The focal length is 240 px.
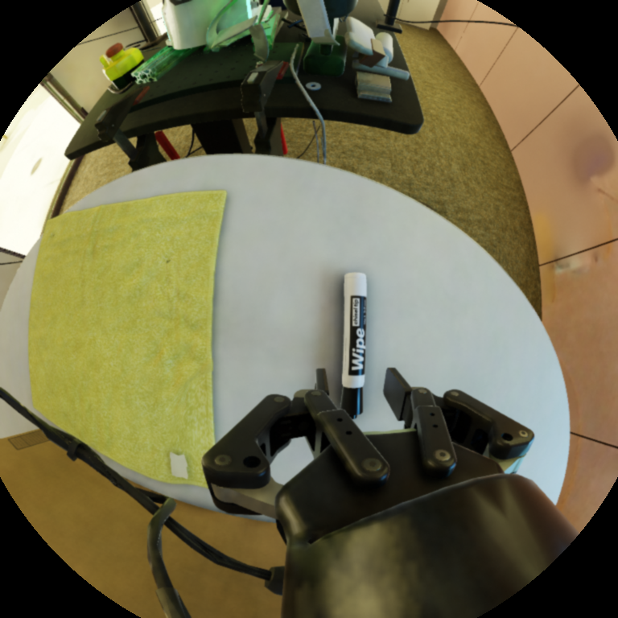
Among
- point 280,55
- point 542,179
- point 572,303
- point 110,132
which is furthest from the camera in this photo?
point 542,179

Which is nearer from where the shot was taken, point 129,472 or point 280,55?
point 129,472

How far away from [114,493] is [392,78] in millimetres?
635

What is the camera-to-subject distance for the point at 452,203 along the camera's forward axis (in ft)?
3.23

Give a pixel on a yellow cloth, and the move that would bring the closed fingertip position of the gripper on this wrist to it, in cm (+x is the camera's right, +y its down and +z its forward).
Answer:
[152,416], offset (-18.8, 5.7, 2.5)

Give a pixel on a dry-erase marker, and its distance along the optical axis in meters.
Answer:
(349, 368), 0.185 meters

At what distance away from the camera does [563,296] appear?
77.1cm

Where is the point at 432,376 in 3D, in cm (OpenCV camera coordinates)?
(11.6, 6.4, 20.2)

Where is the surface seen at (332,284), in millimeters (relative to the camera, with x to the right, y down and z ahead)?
(21, -21, 209)

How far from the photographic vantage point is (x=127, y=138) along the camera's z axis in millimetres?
226

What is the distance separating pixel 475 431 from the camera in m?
0.09

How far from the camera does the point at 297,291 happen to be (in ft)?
0.68

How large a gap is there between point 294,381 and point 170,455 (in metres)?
0.15

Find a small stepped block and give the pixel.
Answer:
[381, 85]

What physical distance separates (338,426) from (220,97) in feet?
1.19

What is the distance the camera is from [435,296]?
20.9cm

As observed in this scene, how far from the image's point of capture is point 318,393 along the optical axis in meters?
0.12

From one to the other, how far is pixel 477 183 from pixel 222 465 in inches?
61.03

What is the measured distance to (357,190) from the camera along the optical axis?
0.716 ft

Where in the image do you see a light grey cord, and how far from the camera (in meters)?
(291,59), 0.194 meters

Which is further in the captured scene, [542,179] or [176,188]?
[542,179]
